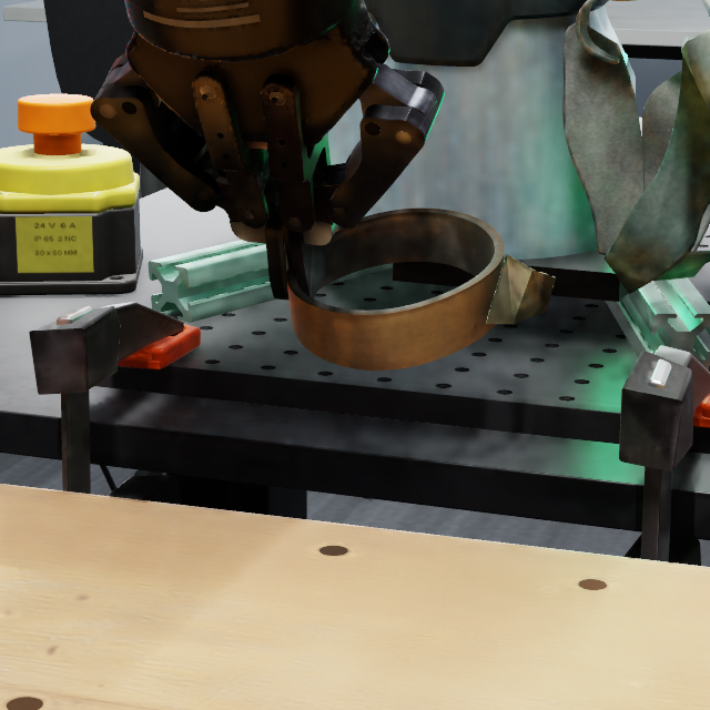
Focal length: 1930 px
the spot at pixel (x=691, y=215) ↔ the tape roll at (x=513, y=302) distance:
4 inches
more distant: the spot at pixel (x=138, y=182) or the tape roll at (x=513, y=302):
The spot at pixel (x=138, y=182)
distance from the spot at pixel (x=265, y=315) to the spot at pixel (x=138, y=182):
6 inches
